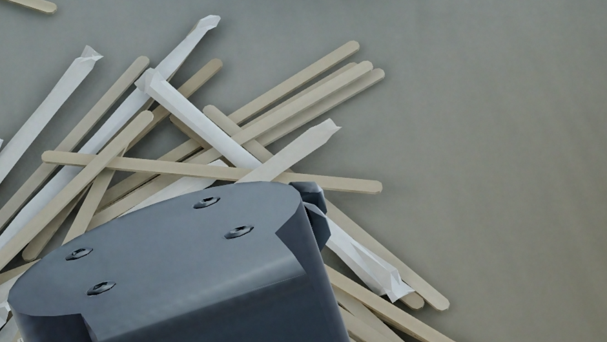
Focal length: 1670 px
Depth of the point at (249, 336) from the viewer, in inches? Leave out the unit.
10.6

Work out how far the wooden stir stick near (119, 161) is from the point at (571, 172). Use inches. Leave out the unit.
7.1

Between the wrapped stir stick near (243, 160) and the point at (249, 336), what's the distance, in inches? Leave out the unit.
16.0

